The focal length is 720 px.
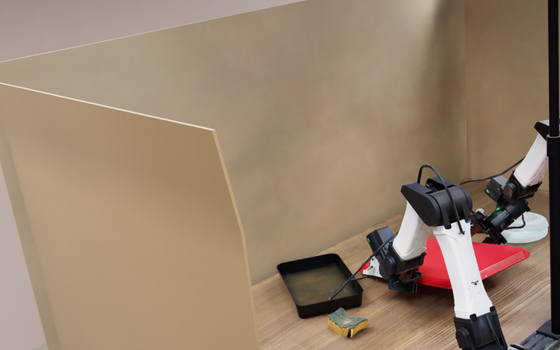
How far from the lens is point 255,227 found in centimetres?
202.2

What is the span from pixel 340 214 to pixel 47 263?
3.173 ft

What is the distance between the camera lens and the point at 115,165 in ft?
3.79

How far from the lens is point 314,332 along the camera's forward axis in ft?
5.83

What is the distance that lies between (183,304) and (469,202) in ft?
2.10

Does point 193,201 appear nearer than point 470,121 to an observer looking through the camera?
Yes

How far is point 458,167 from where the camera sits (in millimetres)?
2626

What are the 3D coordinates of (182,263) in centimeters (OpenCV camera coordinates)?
(-14.9, 13.5, 109.7)

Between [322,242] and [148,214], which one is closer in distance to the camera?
[148,214]

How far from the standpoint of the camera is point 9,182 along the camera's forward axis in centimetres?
154.8

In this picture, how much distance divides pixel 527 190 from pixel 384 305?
0.50 metres

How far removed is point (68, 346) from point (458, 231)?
0.91 m

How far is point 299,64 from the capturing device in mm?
2029

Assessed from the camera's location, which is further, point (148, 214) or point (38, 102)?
point (38, 102)

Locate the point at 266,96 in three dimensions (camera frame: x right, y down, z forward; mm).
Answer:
(-37, -215, 1969)

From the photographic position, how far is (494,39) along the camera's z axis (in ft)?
8.03

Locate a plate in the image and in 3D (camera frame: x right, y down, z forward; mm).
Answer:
(513,235), at (691, 178, 2114)

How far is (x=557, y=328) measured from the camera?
159.8cm
